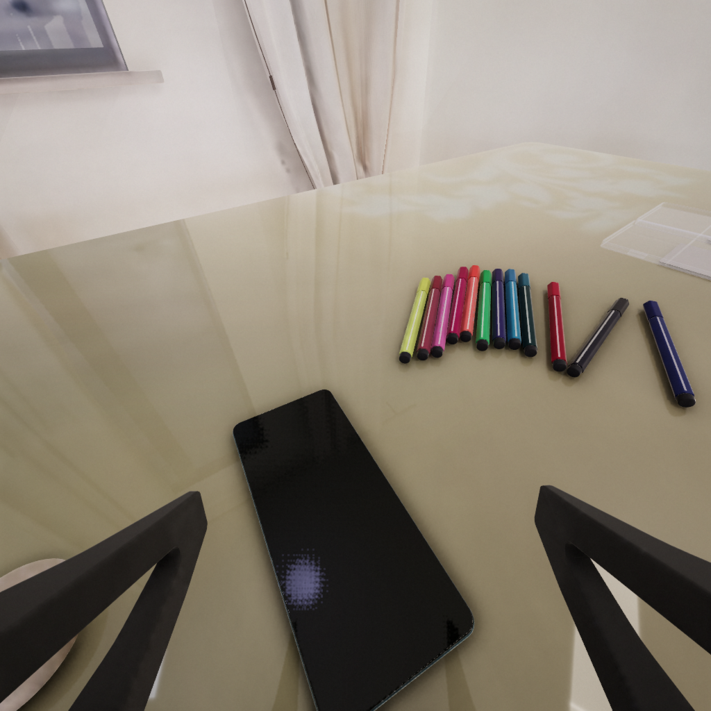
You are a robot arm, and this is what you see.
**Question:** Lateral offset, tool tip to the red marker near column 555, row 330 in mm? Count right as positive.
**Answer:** 167

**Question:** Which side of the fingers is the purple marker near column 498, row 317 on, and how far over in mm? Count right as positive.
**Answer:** 124

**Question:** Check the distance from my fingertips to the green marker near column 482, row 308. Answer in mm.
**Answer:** 264

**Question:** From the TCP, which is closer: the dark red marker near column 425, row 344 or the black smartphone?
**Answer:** black smartphone

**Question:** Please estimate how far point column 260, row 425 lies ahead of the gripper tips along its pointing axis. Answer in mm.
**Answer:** 119

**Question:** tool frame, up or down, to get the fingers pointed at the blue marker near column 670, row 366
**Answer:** down

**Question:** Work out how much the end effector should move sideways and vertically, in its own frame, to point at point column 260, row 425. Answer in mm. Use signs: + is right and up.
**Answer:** (-70, -48)

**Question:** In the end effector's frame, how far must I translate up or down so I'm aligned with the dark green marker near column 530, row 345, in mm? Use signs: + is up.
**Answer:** -12

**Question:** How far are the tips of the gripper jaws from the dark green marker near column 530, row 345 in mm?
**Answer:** 234

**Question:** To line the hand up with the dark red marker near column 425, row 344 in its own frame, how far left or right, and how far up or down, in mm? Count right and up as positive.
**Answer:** (53, -13)

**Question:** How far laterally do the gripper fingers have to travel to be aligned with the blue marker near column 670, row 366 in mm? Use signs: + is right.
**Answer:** 235

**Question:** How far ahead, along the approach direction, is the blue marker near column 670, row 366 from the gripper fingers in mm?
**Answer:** 163

